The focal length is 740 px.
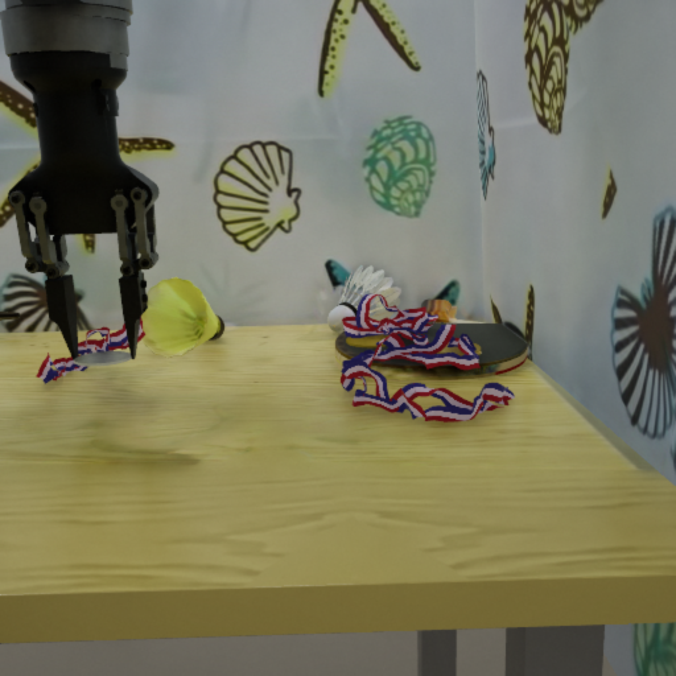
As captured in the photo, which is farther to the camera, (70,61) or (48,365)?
(48,365)

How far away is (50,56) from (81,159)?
0.061 meters

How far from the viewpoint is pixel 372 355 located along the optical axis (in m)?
0.558

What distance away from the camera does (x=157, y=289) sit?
26.09 inches

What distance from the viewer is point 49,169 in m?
0.474

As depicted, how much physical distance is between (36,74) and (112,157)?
0.065 meters

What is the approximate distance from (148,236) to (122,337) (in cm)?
10.1

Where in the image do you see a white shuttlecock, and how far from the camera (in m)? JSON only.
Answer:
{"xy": [383, 284], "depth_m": 0.754}

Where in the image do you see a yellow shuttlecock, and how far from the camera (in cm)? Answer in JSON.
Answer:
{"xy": [167, 312], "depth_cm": 68.3}

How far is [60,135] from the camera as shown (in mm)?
460

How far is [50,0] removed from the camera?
42.4 cm

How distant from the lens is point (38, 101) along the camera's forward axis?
1.509 feet

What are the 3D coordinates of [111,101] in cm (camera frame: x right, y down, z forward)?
(-14.4, -15.1, 47.2)

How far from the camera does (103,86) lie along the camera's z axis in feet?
1.516

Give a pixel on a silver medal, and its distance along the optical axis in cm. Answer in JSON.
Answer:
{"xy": [93, 362], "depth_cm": 50.7}

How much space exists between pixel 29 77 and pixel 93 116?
1.62 inches

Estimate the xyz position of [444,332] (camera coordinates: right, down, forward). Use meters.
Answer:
(0.080, -0.004, 0.558)

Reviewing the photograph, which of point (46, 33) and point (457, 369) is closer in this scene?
point (46, 33)

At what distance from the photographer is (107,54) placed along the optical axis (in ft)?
1.485
